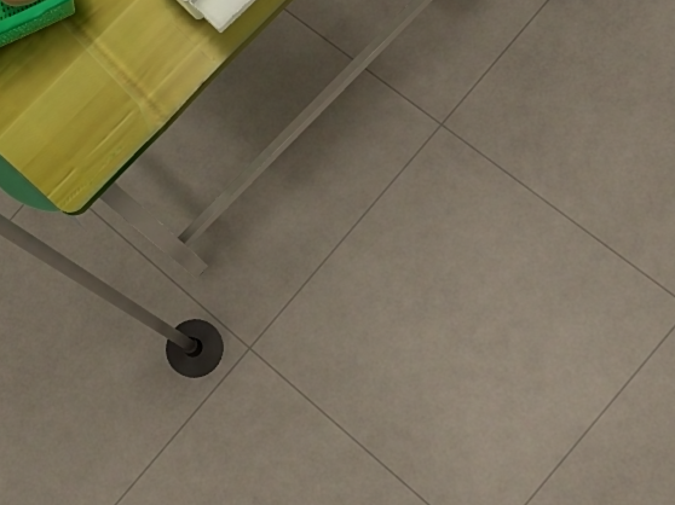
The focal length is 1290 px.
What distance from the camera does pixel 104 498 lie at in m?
2.571

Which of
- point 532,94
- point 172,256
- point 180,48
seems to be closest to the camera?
point 180,48

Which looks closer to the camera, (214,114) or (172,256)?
(172,256)

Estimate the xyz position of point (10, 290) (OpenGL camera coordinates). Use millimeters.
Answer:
(-699, -82, -2711)

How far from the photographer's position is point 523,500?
2444mm

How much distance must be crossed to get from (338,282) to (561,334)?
446 mm

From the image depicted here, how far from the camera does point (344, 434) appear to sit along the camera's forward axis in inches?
99.45

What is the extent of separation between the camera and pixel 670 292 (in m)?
2.493

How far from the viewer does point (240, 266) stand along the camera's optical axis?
2.642m

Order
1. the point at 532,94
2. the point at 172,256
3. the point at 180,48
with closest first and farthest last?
the point at 180,48, the point at 172,256, the point at 532,94

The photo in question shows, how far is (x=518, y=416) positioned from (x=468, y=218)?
401 millimetres

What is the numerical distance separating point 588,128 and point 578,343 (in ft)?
1.417

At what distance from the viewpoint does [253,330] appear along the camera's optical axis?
8.546ft

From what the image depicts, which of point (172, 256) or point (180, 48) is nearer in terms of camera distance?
point (180, 48)

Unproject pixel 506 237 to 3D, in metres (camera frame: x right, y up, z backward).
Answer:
(0.330, 0.030, -2.568)

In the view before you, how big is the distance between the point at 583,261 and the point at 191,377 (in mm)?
806

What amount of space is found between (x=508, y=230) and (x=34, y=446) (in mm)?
1058

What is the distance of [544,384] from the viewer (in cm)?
248.9

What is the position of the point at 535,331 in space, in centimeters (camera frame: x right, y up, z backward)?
(37.8, -15.1, -251.6)

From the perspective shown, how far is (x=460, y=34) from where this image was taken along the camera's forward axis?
8.812 ft

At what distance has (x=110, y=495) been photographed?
101.17 inches

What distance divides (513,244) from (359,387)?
411 millimetres

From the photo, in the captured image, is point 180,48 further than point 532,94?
No
